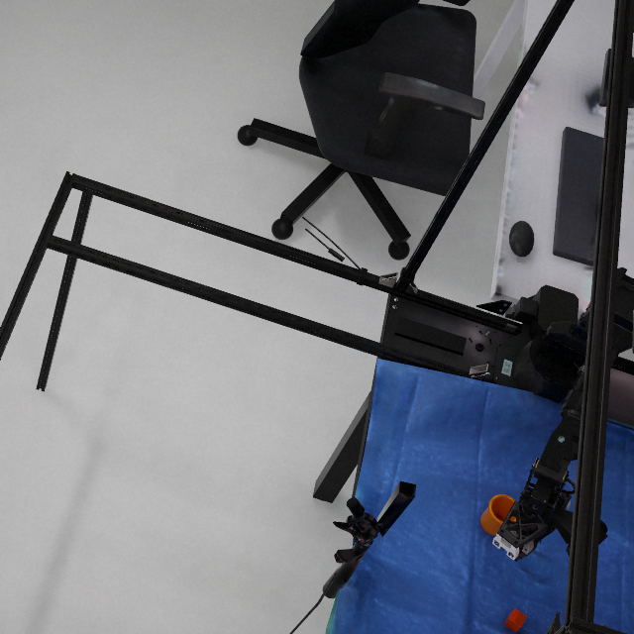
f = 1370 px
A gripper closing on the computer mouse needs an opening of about 0.05 m.
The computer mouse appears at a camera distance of 2.85 m.
